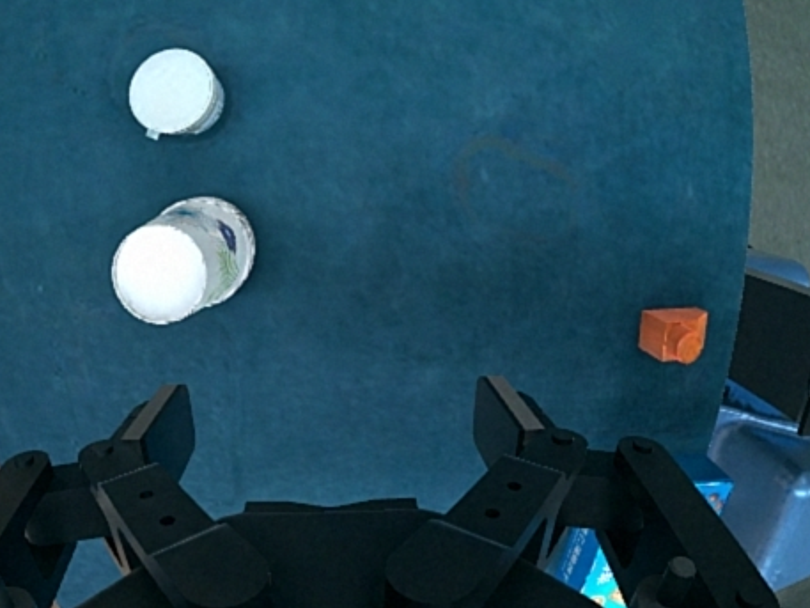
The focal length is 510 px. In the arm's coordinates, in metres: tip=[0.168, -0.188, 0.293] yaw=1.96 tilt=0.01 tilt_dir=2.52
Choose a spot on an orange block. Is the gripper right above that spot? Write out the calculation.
Orange block: at (670, 334)
Going straight down, the gripper lands at: (330, 278)
Offset right in the image ≈ 0.255 m
Offset up in the image ≈ -0.031 m
Image right, in the arm's axes = (cos(yaw), sin(yaw)) = (cos(1.96), sin(1.96)) = (-0.379, 0.925)
Image up, in the arm's axes = (-sin(yaw), cos(yaw)) = (-0.925, -0.379)
Move = offset right * image right + offset up * image up = 0.255 * (-0.379, 0.925) + (-0.031) * (-0.925, -0.379) = (-0.068, 0.248) m
Goal = tip + move = (0.168, -0.188) + (-0.068, 0.248) = (0.100, 0.060) m
Length of the move = sqrt((-0.068)^2 + 0.248^2) = 0.257 m
Lined up (within 0.02 m)? 0.257 >= 0.02, so no
